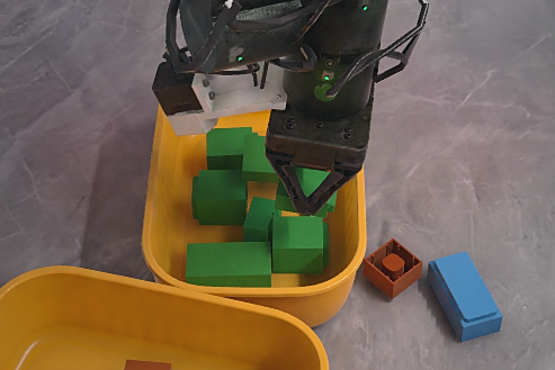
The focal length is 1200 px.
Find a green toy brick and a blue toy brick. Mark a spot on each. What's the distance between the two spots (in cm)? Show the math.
Green toy brick: at (311, 240), depth ≈ 91.3 cm
Blue toy brick: at (466, 286), depth ≈ 89.3 cm
Gap in the image plane ≈ 11.9 cm
Depth gap = 91.3 - 89.3 = 2.0 cm
Straight-line distance = √(gap in the image plane² + depth gap²) = √(11.9² + 2.0²) = 12.1 cm
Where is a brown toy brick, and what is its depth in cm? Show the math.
Location: (385, 274)
Edge pixels: (375, 250), (410, 285)
Size in pixels = √((410 - 375)² + (285 - 250)²) = 49 px
True size ≈ 3.7 cm
Distance = focal length · true size / size in pixels = 1200 · 3.7 / 49 = 90.6 cm
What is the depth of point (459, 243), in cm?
95.4
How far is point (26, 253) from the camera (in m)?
0.95
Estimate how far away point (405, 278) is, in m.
0.91
